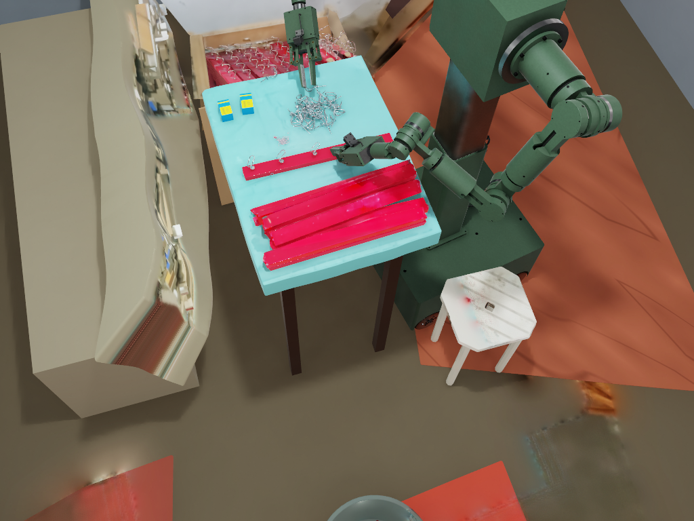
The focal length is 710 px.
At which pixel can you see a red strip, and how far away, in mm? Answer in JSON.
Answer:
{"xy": [293, 212], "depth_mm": 1982}

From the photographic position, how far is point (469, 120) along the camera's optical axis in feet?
7.031

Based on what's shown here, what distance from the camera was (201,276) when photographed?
2.359m

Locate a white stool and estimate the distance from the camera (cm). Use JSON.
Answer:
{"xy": [463, 302], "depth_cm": 251.7}

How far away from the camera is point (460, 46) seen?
6.303 feet

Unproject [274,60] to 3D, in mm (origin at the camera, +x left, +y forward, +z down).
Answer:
(279, 2734, -765)

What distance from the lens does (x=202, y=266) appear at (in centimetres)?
243.1

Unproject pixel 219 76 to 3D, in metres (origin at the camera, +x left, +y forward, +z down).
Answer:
(0.482, 2.707, -0.696)

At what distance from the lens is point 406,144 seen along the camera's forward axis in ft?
5.906

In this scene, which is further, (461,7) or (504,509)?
(504,509)

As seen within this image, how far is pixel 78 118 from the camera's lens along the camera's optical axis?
2.789m

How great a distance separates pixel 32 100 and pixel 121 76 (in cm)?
56.8

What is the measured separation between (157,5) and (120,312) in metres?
1.603

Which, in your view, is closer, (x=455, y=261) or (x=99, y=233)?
(x=99, y=233)

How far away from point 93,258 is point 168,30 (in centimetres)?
115.6

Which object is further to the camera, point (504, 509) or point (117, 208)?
point (504, 509)

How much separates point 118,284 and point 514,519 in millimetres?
1638

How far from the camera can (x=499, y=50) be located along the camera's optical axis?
175.9cm

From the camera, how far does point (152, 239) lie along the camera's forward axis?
2080 millimetres
